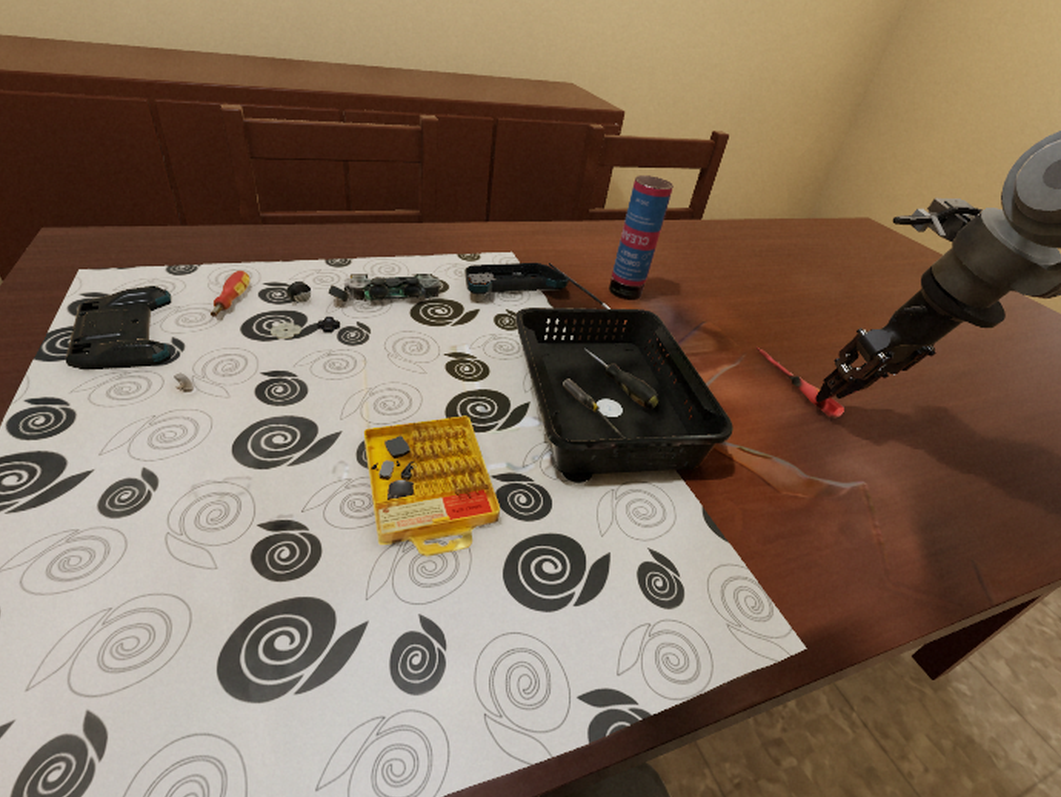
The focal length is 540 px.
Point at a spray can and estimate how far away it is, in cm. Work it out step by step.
Location: (634, 263)
Edge pixels: (621, 298), (655, 177)
Size in pixels = √((655 - 621)² + (298 - 177)²) = 126 px
Physical size ≈ 18.2 cm
Distance = focal length × physical size / size in pixels = 540 × 18.2 / 126 = 78.0 cm
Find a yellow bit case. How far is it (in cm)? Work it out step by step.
Location: (446, 486)
Edge pixels: (372, 495), (490, 480)
Size in pixels = √((490 - 372)² + (495 - 480)²) = 119 px
Physical size ≈ 10.7 cm
Distance = focal length × physical size / size in pixels = 540 × 10.7 / 119 = 48.6 cm
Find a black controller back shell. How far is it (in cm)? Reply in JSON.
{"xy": [109, 325], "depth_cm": 60.9}
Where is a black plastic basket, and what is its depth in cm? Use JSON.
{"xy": [640, 450], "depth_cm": 53.5}
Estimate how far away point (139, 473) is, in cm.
47.7
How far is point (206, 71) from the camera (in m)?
1.458
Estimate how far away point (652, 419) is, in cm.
62.3
